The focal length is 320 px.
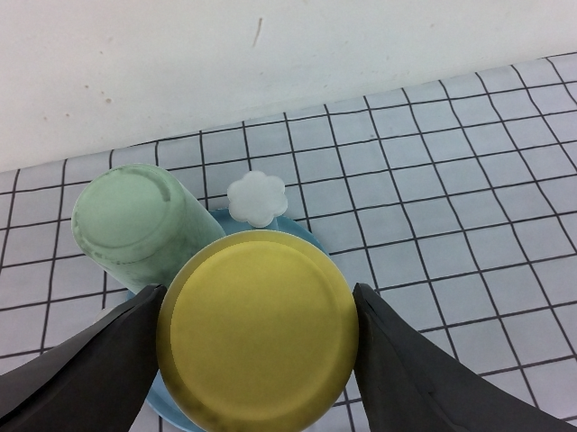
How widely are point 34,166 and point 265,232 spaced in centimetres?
35.1

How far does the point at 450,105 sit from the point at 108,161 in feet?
1.24

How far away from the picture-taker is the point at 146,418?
24.1cm

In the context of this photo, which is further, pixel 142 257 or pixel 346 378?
pixel 142 257

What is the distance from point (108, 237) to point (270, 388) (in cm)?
11.6

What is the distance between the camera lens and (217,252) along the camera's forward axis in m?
0.10

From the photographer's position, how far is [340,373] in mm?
83

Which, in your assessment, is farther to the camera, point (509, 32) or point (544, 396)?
point (509, 32)

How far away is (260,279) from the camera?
9.3 cm

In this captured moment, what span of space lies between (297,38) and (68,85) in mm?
198

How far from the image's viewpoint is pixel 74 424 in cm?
6.3

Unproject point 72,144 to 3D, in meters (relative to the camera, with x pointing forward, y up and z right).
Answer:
(0.325, 0.073, -0.219)

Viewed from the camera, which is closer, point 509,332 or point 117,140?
point 509,332

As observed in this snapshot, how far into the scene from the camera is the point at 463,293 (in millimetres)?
278

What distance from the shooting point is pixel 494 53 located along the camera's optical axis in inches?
14.46

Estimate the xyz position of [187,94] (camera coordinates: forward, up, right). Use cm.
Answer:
(30.7, 11.7, -9.6)

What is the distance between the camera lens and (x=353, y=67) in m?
0.33

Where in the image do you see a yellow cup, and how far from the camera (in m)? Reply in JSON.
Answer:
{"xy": [256, 363], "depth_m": 0.084}
